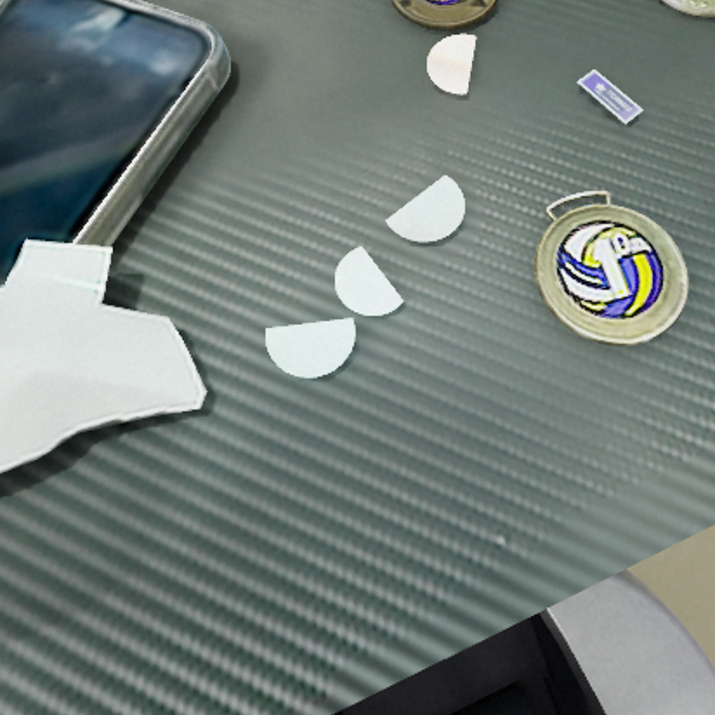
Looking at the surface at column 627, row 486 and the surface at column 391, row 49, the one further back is the surface at column 391, row 49.
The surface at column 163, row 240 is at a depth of 0.13 metres.
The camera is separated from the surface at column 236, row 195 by 0.13 metres.
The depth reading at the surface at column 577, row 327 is 0.10 metres.
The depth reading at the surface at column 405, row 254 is 0.12 metres.
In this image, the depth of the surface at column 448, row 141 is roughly 0.12 metres.
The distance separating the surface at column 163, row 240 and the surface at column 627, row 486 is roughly 0.13 metres.
